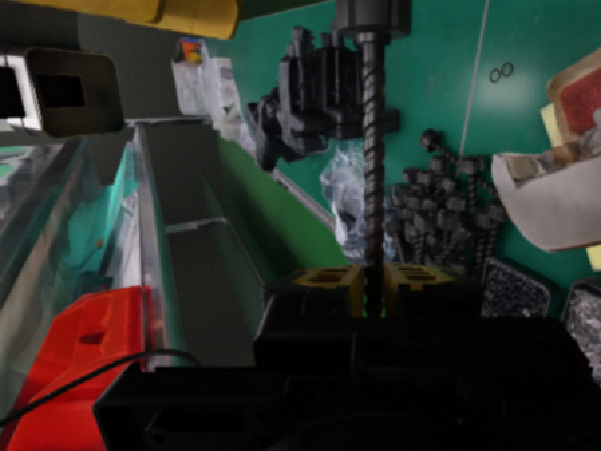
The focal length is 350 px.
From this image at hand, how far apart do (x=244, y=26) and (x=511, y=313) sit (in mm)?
1174

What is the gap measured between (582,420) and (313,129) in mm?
449

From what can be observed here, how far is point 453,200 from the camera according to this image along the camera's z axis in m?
0.36

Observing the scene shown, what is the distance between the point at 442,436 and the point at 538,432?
0.72 inches

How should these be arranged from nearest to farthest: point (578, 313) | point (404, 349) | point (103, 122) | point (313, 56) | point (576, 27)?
1. point (404, 349)
2. point (103, 122)
3. point (576, 27)
4. point (578, 313)
5. point (313, 56)

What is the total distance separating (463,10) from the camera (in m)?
0.34

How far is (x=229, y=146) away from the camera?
1.83 m

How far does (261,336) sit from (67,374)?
18.22 inches

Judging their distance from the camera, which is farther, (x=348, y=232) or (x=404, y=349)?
(x=348, y=232)

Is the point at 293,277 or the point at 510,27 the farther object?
the point at 510,27

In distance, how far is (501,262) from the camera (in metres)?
0.33

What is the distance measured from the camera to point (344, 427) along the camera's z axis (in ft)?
0.20

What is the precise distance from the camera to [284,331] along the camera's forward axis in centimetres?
7.9

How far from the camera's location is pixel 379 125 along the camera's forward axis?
0.410 feet

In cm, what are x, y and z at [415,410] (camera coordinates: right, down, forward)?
(2.2, 3.4, 6.2)

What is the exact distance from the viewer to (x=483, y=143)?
34.4 centimetres

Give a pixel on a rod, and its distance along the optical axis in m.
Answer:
(372, 20), 0.106 m

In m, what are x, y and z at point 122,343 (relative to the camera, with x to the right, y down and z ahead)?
(-0.208, 0.144, 0.492)
